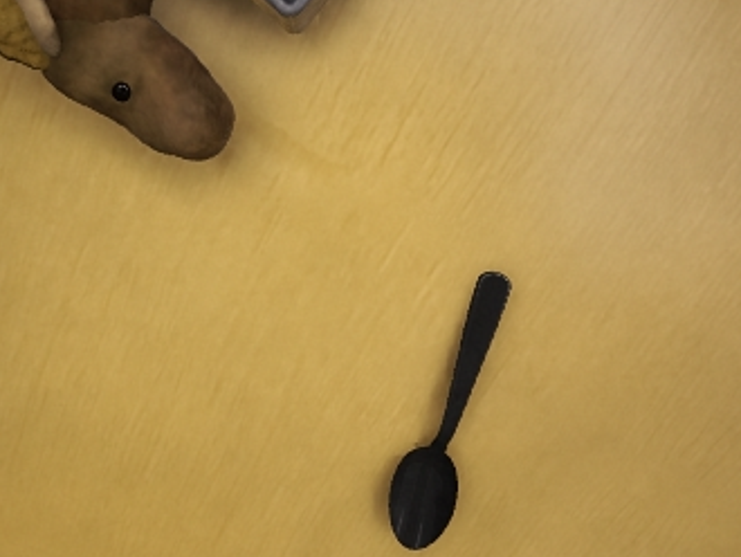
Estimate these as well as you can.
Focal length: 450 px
how far from the black spoon at column 423, row 524 are the gripper tips right now
In cm, please.
About 16.4 cm.

Gripper-frame vertical error to the spot at column 252, row 93, in cm?
Up: 11.1 cm.

In which lateral direction, left or right, does the spot at column 712, row 196 sit relative to the gripper?
Right.

What is the depth gap between the gripper fingertips and the spot at column 252, row 93, along the approach direction only, in cm?
About 12.7 cm.

what sideways move puts the gripper in line with the spot at column 252, row 93, in cm?
Left: 3.9 cm.

